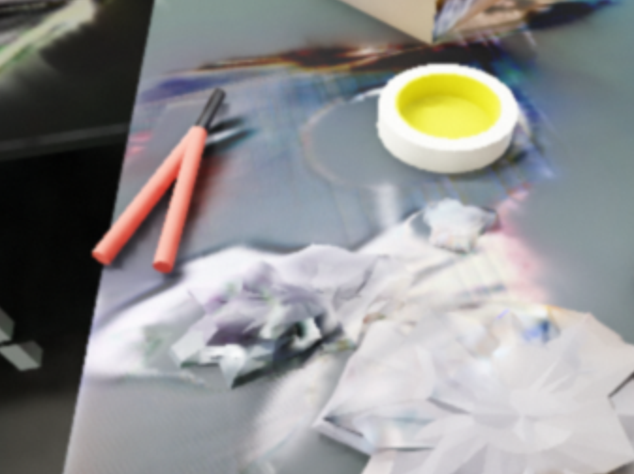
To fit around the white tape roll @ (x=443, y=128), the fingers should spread 4 in.
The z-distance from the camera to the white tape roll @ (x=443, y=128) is 16 in.
